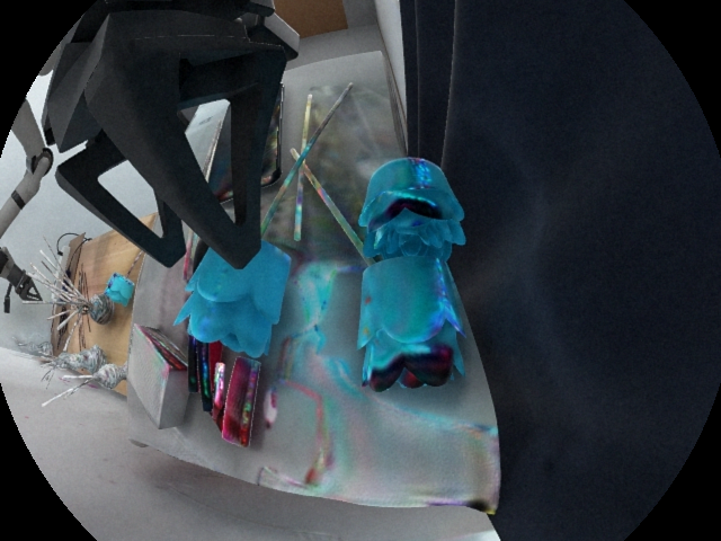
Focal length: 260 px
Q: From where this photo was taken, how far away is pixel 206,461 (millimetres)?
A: 119 millimetres
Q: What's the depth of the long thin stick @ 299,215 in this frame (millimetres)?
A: 160 millimetres
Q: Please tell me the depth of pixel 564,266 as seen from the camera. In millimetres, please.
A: 61 millimetres
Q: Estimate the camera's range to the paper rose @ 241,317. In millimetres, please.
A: 107 millimetres
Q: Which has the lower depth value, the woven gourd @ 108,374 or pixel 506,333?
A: pixel 506,333
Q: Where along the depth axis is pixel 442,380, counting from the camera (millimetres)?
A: 89 millimetres
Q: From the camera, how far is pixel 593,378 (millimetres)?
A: 48 millimetres
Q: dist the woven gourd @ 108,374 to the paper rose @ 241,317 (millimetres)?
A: 363 millimetres
